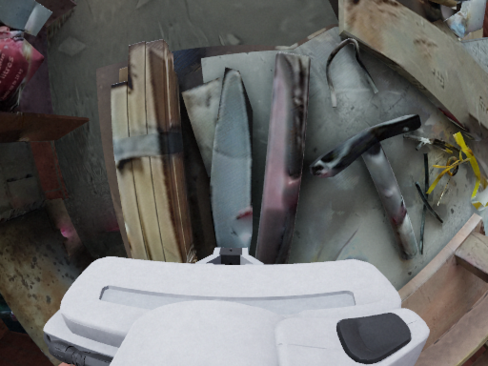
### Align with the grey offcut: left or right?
left

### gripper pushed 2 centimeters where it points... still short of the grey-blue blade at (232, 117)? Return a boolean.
false

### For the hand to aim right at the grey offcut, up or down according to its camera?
up

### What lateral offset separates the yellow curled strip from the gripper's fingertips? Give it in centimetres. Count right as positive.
28.8

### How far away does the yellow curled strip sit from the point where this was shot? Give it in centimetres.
19.4

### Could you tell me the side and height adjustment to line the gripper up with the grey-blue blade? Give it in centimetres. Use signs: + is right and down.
[0.1, -11.9]

